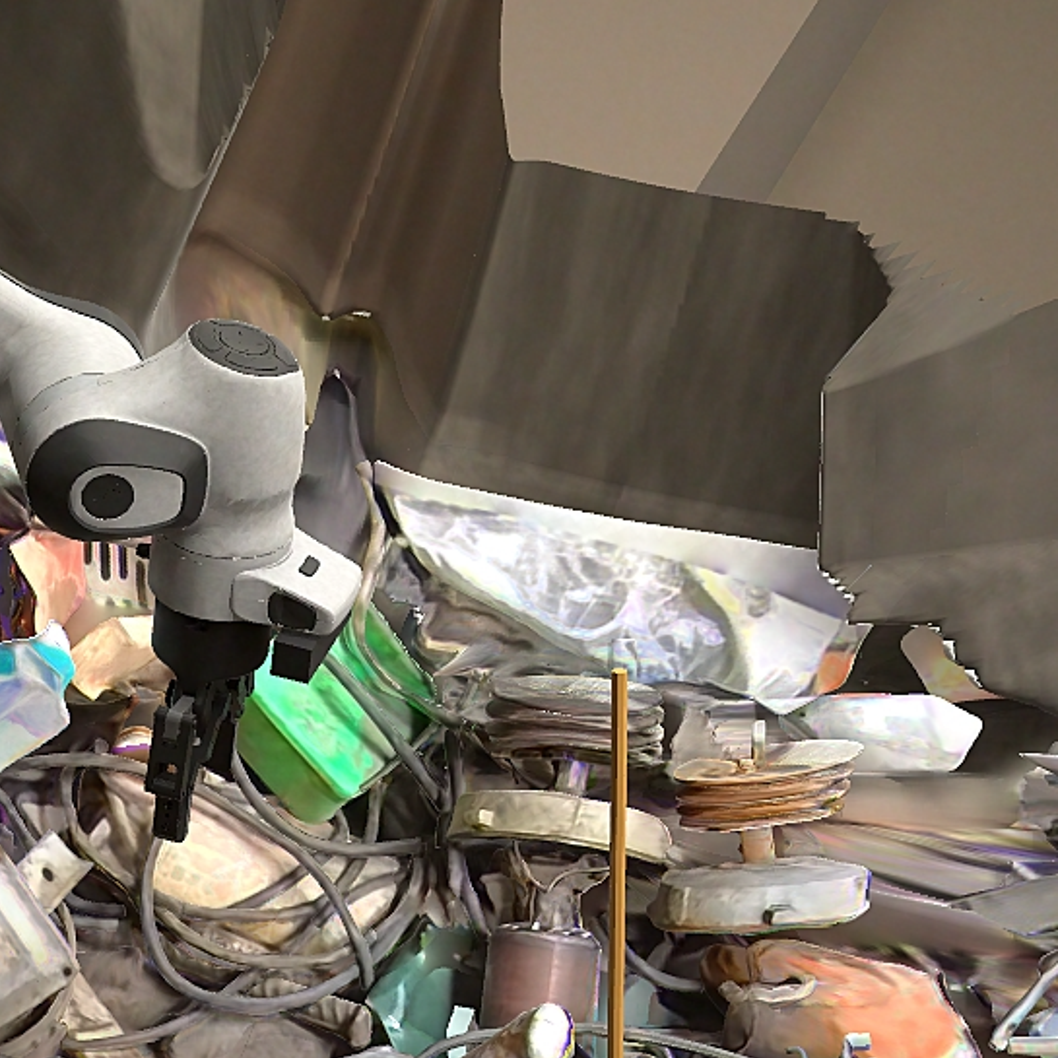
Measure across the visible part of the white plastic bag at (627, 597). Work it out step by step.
Real size: about 32.0 cm
Endpoints: (411, 554), (859, 644)
Size in the image = sqrt((859 - 411)^2 + (644 - 554)^2) = 457 px
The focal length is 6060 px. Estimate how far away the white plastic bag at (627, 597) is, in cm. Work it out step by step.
Distance = focal length * real size / size in the image = 6060 * 32.0 / 457 = 424.3 cm
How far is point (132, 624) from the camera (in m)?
4.120
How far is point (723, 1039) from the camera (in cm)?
407.3
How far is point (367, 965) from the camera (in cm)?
409.6
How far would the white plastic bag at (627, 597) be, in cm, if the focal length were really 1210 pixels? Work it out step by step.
Distance = focal length * real size / size in the image = 1210 * 32.0 / 457 = 84.7 cm
